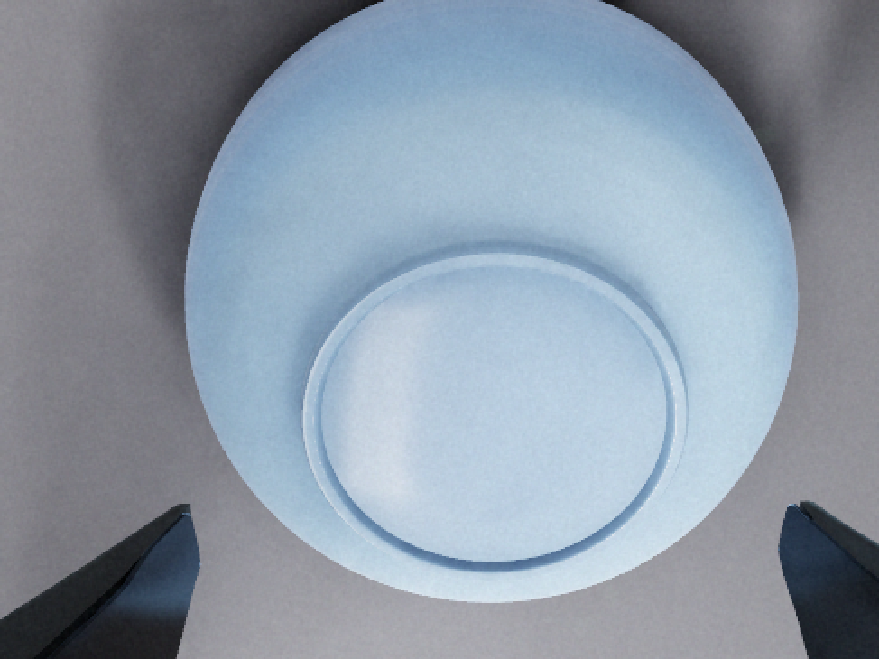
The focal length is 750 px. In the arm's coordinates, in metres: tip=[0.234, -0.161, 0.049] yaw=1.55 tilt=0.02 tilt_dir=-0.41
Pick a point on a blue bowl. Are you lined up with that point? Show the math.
Blue bowl: at (513, 217)
Going straight down, the gripper lands at: (487, 443)
Gap right in the image: about 0.004 m
Gap up in the image: about 0.038 m
Image right, in the arm's axes = (cos(yaw), sin(yaw)) = (cos(1.55), sin(1.55)) = (0.021, 1.000)
Image up, in the arm's axes = (-sin(yaw), cos(yaw)) = (-1.000, 0.021)
Move = gap right * image right + gap up * image up = 0.004 * (0.021, 1.000) + 0.038 * (-1.000, 0.021) = (-0.038, 0.005) m
New position = tip + move = (0.234, -0.161) + (-0.038, 0.005) = (0.196, -0.156) m
Length of the move = sqrt((-0.038)^2 + 0.005^2) = 0.038 m
Lined up (within 0.02 m)? 0.038 >= 0.02, so no
